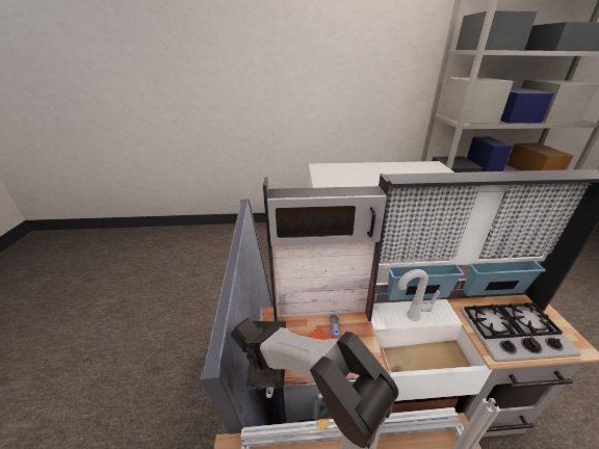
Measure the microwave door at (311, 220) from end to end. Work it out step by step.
Real size ≈ 32.4 cm
Endpoints: (269, 222), (383, 217)
Size in the image = √((383 − 269)² + (222 − 217)²) = 114 px
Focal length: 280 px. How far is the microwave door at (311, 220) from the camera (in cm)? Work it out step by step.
Distance = focal length × real size ÷ size in the image = 280 × 32.4 ÷ 114 = 79.6 cm
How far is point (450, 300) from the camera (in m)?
1.118
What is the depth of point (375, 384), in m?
0.424
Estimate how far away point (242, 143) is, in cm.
226.8
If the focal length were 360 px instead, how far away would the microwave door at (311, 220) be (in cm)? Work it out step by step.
Distance = focal length × real size ÷ size in the image = 360 × 32.4 ÷ 114 = 102.3 cm
